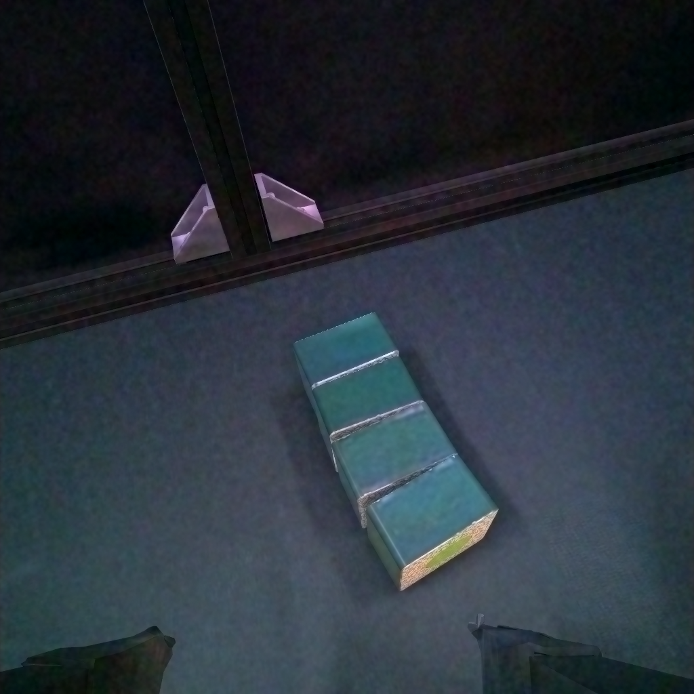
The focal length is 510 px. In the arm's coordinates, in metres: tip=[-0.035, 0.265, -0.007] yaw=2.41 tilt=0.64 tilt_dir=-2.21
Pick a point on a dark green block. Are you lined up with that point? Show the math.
Dark green block: pixel (451, 520)
Going straight down, the gripper lands at: (346, 663)
Gap right in the picture ≈ 0.035 m
Gap up in the picture ≈ 0.036 m
Picture right, in the arm's axes = (cos(yaw), sin(yaw)) = (cos(2.41), sin(2.41)) = (-0.744, 0.668)
Picture up, in the arm's axes = (-sin(yaw), cos(yaw)) = (-0.668, -0.744)
Move = gap right × picture right + gap up × picture up = 0.035 × (-0.744, 0.668) + 0.036 × (-0.668, -0.744) = (-0.050, -0.003) m
New position = tip + move = (-0.035, 0.265) + (-0.050, -0.003) = (-0.085, 0.262) m
Length of the move = √((-0.050)² + (-0.003)²) = 0.050 m
Lined up (within 0.02 m)? 0.050 ≥ 0.02, so no
